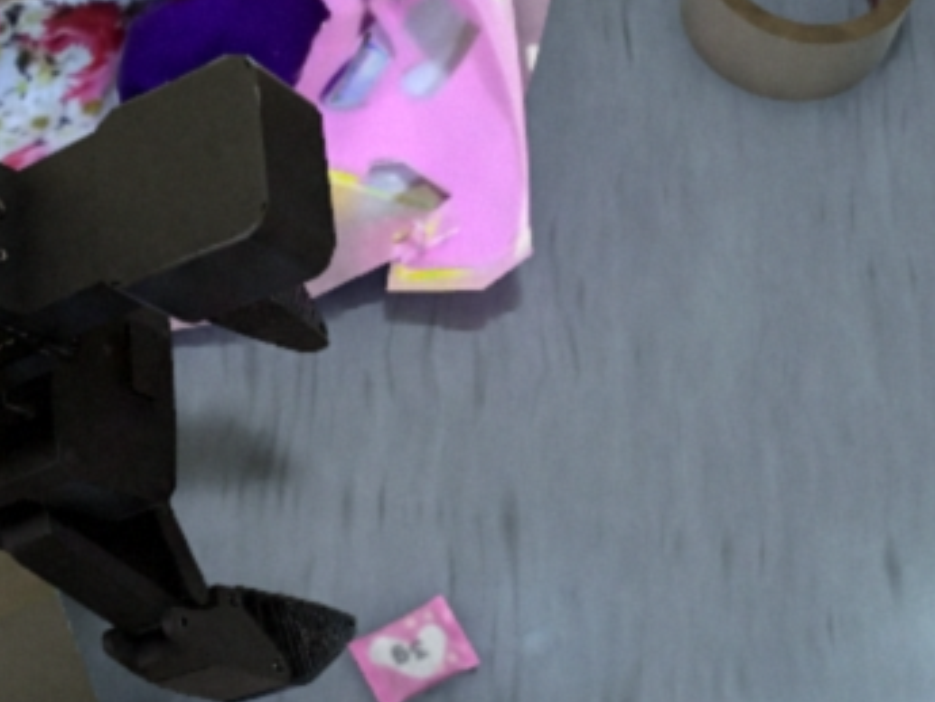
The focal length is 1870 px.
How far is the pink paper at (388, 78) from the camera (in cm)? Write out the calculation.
True span ≈ 8.7 cm
Endpoints: (298, 81), (519, 74)
Span in pixels = √((519 − 298)² + (81 − 74)²) = 221 px
Depth = focal length × true span / span in pixels = 1870 × 8.7 / 221 = 73.6 cm
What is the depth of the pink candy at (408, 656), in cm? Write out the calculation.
True span ≈ 3.9 cm
Endpoints: (366, 679), (460, 629)
Span in pixels = √((460 − 366)² + (679 − 629)²) = 106 px
Depth = focal length × true span / span in pixels = 1870 × 3.9 / 106 = 68.8 cm
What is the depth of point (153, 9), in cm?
73.3
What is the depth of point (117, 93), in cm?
74.0
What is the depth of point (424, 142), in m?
0.740
